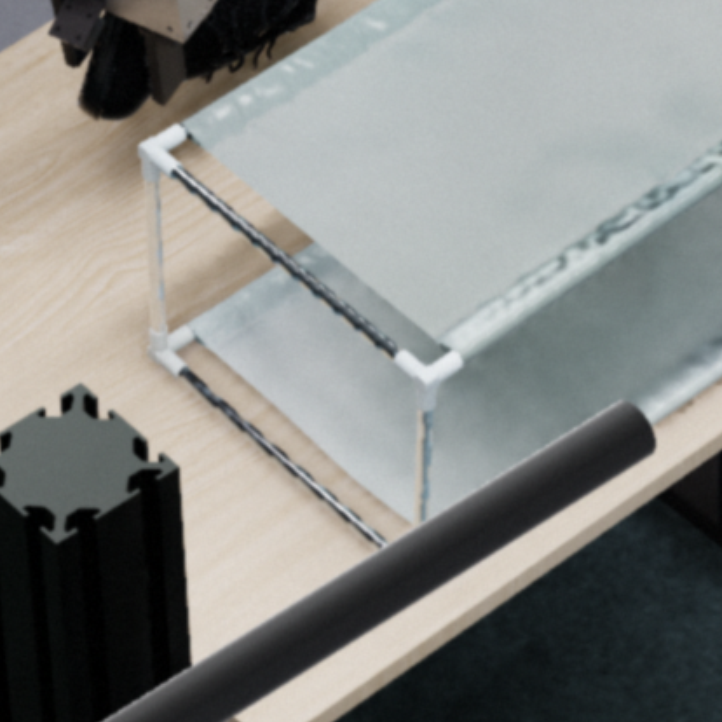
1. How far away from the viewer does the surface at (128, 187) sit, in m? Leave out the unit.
4.5
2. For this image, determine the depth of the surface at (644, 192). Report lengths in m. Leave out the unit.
4.3
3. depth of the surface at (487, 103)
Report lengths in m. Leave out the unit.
4.3
